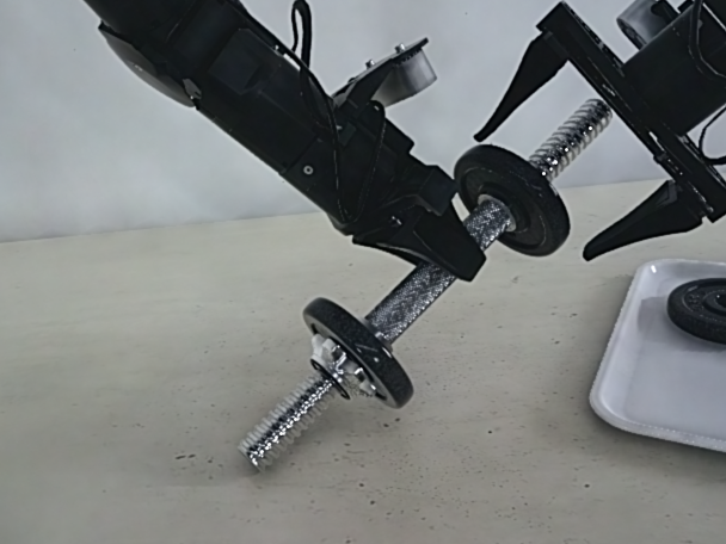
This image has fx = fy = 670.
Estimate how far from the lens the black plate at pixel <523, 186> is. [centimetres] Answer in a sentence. The range from the camera to the black plate at pixel <523, 186> is 43.8 cm.
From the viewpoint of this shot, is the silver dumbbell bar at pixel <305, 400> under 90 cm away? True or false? true
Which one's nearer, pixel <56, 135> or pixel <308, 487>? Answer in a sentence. Between pixel <56, 135> and pixel <308, 487>, the one that comes first in depth is pixel <308, 487>.
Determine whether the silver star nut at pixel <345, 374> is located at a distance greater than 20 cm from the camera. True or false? true
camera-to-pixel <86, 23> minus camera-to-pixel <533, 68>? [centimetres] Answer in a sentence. The distance from the camera to pixel <86, 23> minus the distance to pixel <533, 68> comes out to 37.0 cm.
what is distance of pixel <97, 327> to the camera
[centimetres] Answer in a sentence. Pixel <97, 327> sits 63.3 cm from the camera.
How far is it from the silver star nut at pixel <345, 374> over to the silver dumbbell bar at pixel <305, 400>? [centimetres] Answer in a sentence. The straight-line distance between the silver star nut at pixel <345, 374> and the silver dumbbell bar at pixel <305, 400> is 3.1 cm.
